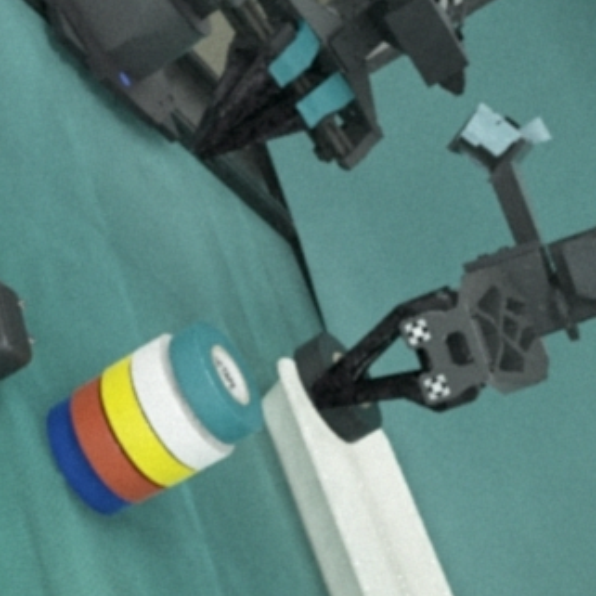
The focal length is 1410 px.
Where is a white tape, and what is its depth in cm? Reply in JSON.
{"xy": [182, 433], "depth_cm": 76.3}
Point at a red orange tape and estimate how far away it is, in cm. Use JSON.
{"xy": [127, 483], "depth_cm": 78.0}
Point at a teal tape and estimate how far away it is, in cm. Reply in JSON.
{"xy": [221, 405], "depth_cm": 76.4}
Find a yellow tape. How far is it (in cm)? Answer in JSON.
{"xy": [132, 413], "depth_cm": 76.8}
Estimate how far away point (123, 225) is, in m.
1.097
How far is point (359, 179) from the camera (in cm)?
156.0
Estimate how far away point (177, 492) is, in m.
0.926
